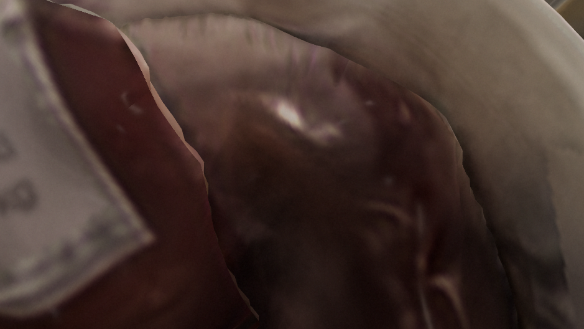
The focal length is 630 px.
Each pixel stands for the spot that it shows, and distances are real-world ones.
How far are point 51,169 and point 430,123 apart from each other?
0.231 ft

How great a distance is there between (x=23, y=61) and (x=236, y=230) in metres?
0.071

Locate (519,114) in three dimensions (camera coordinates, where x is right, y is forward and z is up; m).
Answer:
(0.045, 0.125, 0.010)

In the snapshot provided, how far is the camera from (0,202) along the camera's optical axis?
104 mm

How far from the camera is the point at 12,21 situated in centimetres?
10.0

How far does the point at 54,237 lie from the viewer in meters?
0.104

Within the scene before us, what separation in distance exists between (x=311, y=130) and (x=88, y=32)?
0.042 m

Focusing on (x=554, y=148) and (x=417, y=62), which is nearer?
(x=554, y=148)

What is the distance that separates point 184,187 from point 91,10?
0.223 ft

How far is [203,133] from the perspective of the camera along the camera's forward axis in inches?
5.59

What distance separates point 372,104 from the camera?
0.115 metres

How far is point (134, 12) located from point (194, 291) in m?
0.074

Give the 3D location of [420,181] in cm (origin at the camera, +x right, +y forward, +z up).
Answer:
(2.5, 12.4, -0.3)

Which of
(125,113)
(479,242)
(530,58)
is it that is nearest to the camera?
(125,113)

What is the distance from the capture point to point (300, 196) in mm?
143

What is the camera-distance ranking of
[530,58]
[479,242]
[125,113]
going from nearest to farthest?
[125,113]
[530,58]
[479,242]

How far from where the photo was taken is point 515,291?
138 mm

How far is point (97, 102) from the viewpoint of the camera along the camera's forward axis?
96 millimetres

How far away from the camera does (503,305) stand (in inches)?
5.36

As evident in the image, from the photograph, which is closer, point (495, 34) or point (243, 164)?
point (495, 34)

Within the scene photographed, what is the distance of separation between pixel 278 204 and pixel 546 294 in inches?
2.42

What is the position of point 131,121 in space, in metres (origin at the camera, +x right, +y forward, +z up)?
(-0.024, 0.096, 0.007)
